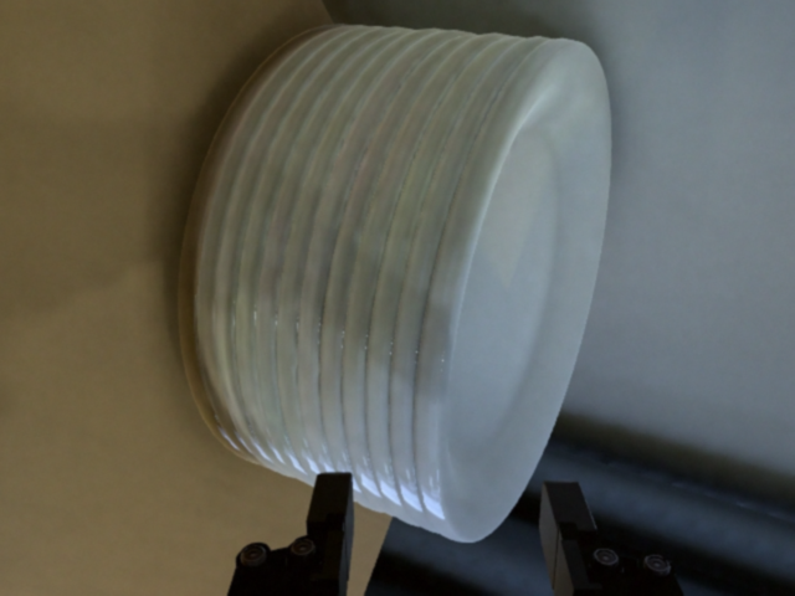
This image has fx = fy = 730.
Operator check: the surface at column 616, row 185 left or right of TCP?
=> Right.
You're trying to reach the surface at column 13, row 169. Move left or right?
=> Left.
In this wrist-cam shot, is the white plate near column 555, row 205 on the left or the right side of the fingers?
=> Right.
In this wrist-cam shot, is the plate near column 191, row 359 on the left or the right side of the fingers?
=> Left.
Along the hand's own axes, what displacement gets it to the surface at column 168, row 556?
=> Left by 0.110 meters, down by 0.105 meters and forward by 0.094 meters.
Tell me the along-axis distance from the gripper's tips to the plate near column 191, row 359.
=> 0.086 meters.
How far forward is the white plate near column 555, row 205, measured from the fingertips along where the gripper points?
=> 0.189 meters.
